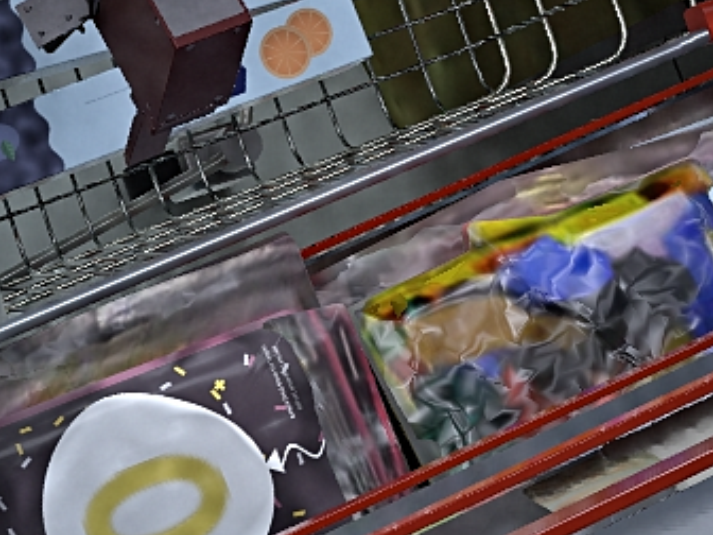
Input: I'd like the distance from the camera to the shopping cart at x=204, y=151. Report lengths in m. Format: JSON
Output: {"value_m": 2.78}
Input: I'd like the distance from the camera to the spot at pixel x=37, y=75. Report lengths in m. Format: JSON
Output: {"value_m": 2.41}
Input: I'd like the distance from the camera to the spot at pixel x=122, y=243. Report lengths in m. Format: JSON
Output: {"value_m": 2.43}
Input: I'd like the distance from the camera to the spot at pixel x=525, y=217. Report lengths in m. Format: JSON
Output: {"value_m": 2.11}
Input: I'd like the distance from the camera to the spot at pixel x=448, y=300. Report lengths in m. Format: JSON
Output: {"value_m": 2.08}
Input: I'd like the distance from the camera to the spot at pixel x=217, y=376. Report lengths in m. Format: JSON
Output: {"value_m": 2.04}
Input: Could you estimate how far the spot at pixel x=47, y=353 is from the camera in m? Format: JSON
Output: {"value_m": 2.03}
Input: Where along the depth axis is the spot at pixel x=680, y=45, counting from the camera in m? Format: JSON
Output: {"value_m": 2.30}
